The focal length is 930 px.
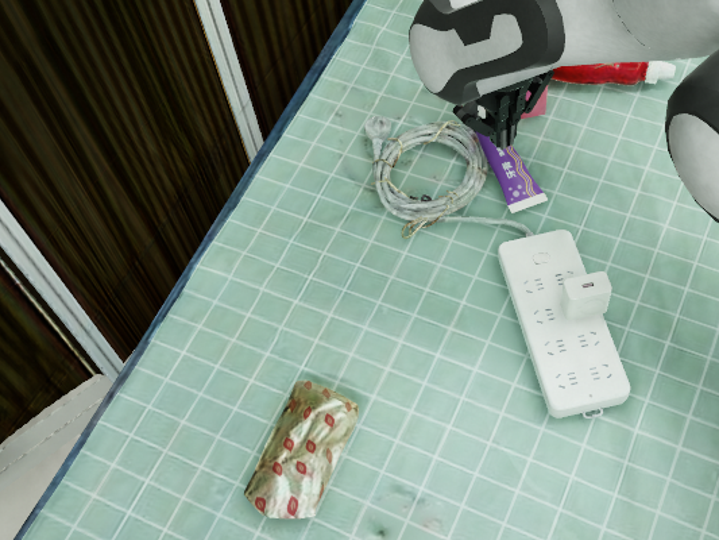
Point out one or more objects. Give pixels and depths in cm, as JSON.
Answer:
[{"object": "power strip cable", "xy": [478, 220], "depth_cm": 119.6}, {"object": "white adapter", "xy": [584, 304], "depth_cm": 105.3}, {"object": "shiny patterned package", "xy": [300, 434], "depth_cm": 103.8}, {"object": "gray coiled power cord", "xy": [404, 208], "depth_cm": 122.0}, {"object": "white power strip", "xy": [568, 385], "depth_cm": 103.9}, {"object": "purple toothpaste tube", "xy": [520, 184], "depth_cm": 120.9}]

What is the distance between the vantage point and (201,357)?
3.757 ft

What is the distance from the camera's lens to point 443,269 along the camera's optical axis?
1.172 m

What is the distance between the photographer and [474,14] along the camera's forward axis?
722mm

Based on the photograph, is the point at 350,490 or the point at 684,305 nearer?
the point at 350,490

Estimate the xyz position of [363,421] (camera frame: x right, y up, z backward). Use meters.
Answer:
(0.005, -0.176, -1.076)

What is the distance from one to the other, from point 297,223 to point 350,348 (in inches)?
8.08

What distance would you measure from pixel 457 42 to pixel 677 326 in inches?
20.11

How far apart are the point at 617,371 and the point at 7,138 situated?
878 mm

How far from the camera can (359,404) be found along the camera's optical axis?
1.088 metres

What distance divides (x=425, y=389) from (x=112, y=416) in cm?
37.8

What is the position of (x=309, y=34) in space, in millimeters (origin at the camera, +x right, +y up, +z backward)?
(-95, 450, -1768)

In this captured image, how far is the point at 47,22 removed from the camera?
4.185ft

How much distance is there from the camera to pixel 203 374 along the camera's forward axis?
1132 millimetres

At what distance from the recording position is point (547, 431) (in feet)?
3.424

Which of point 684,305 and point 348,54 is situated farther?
point 348,54

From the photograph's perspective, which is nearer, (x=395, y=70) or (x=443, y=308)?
(x=443, y=308)

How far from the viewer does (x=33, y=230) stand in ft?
4.651
